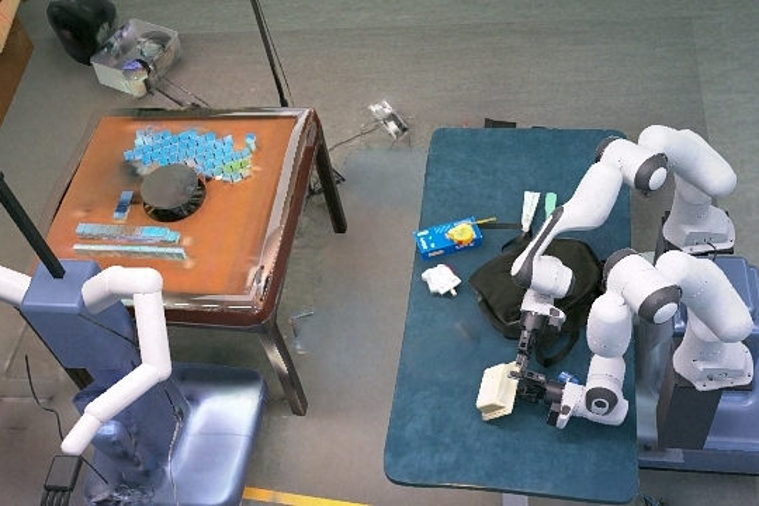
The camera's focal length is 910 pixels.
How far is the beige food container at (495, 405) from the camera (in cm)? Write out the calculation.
Real size ≈ 16.3 cm
Edge pixels: (491, 418), (503, 364)
Apparent size = √((503 - 491)² + (418 - 364)²) = 55 px
Distance from the camera = focal length · real size / apparent size = 910 · 16.3 / 55 = 269.7 cm
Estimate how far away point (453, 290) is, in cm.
294.4
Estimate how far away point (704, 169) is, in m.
2.64
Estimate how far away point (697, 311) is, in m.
2.37
